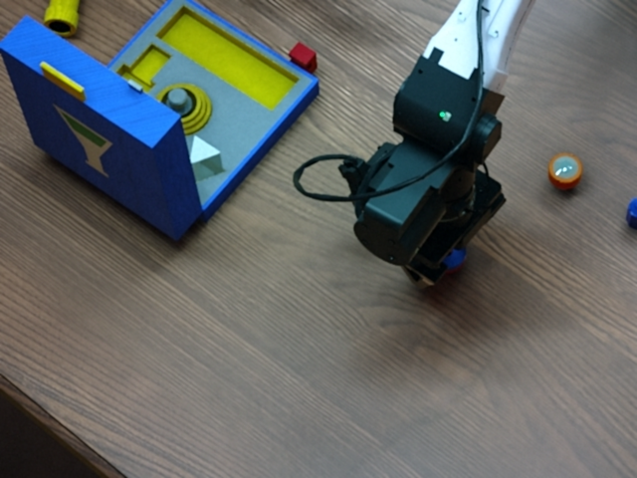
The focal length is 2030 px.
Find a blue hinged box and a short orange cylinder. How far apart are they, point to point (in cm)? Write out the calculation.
Blue hinged box: at (132, 148), depth ≈ 178.5 cm
Short orange cylinder: at (561, 164), depth ≈ 192.3 cm
Gap in the image plane ≈ 39.4 cm
Depth gap = 192.3 - 178.5 = 13.8 cm
Distance = √(gap in the image plane² + depth gap²) = √(39.4² + 13.8²) = 41.7 cm
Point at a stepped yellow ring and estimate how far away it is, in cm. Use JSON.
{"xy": [207, 110], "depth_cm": 196.9}
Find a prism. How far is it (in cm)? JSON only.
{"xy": [211, 162], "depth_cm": 192.2}
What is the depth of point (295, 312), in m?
1.900
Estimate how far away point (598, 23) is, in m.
2.031
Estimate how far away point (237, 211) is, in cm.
195.2
